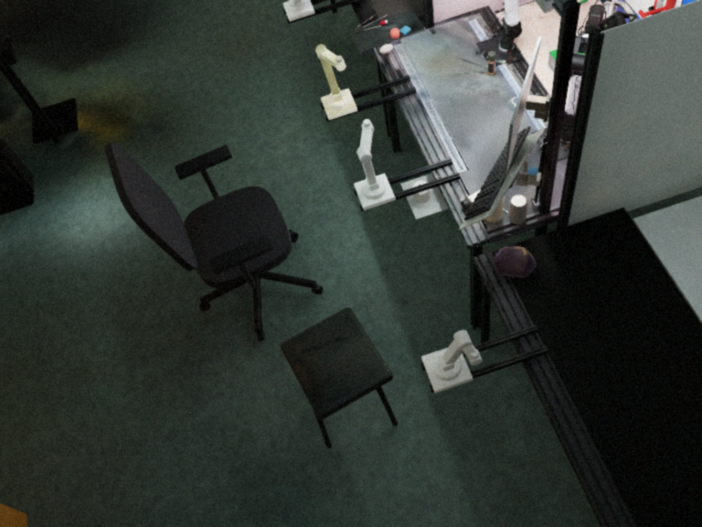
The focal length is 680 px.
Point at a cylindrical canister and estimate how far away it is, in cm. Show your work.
Pixel: (515, 209)
Opposite edges: (517, 224), (519, 194)
Apparent size = √((519 - 517)² + (224 - 194)²) = 30 px
Real size ≈ 11.5 cm
Distance = focal length · real size / apparent size = 680 · 11.5 / 30 = 260.7 cm
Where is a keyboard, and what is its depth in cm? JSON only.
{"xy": [487, 198], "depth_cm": 220.6}
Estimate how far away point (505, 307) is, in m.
2.44
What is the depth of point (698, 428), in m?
2.12
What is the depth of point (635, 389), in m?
2.21
